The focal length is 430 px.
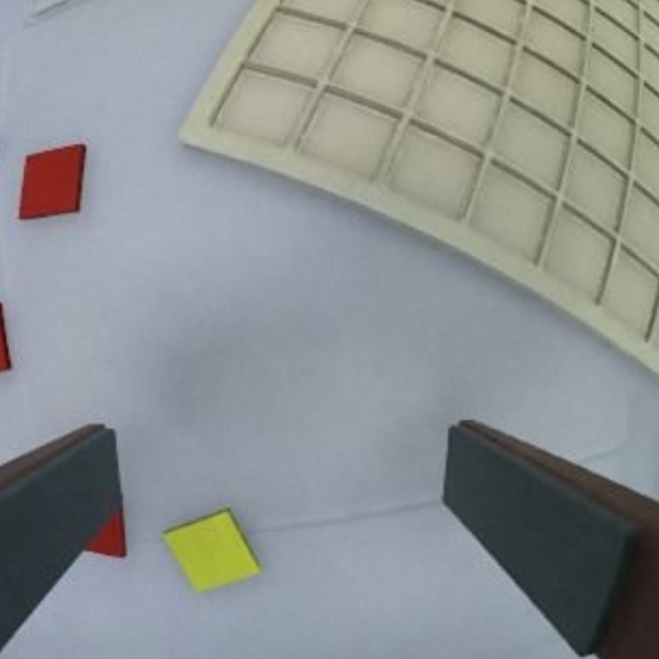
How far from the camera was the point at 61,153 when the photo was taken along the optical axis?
12.2 centimetres

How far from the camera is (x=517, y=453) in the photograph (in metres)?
0.070

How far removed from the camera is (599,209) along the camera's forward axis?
0.436 feet

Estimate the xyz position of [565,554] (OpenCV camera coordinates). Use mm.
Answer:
(34, 30, 48)

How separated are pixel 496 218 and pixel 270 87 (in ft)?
0.279

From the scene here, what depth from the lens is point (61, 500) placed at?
0.188 ft

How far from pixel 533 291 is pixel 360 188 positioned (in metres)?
0.064

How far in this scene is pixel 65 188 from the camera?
0.122 meters

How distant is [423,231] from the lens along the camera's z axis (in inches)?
4.97

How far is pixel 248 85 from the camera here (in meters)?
0.126

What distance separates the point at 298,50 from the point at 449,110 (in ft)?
0.180

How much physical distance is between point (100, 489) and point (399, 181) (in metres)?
0.119

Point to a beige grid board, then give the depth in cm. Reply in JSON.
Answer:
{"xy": [459, 128], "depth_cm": 13.0}

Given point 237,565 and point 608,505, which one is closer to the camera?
point 608,505

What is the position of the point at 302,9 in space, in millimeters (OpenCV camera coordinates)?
(-5, -119, 127)

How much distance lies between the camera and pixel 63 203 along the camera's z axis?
0.399 feet

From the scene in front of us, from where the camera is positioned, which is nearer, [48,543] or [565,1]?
[48,543]
